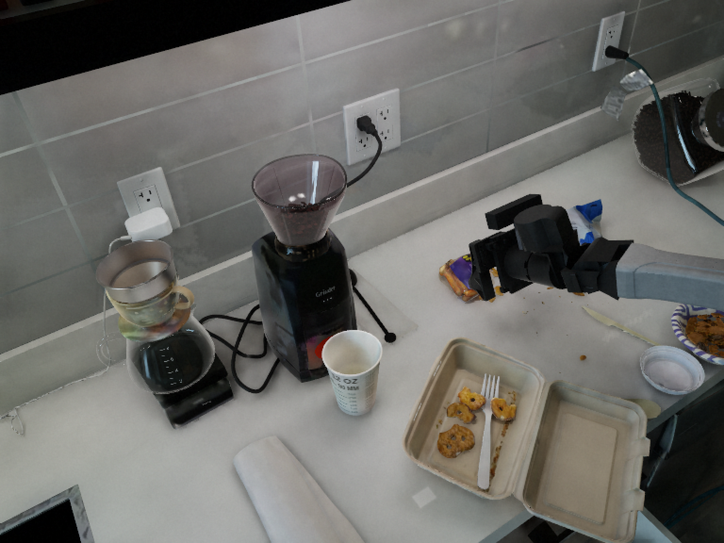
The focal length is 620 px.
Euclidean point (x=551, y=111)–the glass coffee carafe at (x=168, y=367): 0.972 meters.
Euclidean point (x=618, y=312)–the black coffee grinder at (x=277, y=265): 0.612 meters.
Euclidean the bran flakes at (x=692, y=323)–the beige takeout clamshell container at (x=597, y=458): 0.332 meters.
